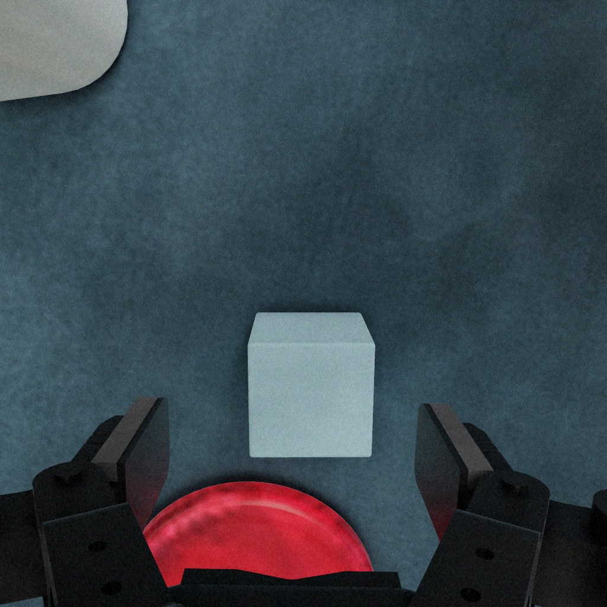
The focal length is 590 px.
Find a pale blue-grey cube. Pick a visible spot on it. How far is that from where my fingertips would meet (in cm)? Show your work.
Where the fingertips would meet: at (292, 436), depth ≈ 15.1 cm
Pale blue-grey cube: at (324, 416), depth ≈ 17.0 cm
Ahead = object depth - fingertip depth = 17.0 - 15.1 = 1.9 cm
Right of the fingertips ≈ 0.9 cm
Down from the fingertips ≈ -0.1 cm
Distance = √(ahead² + right² + down²) = √(1.9² + 0.9² + (-0.1)²) = 2.1 cm
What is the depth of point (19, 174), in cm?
19.0
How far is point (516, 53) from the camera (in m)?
0.183
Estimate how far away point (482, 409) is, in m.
0.210
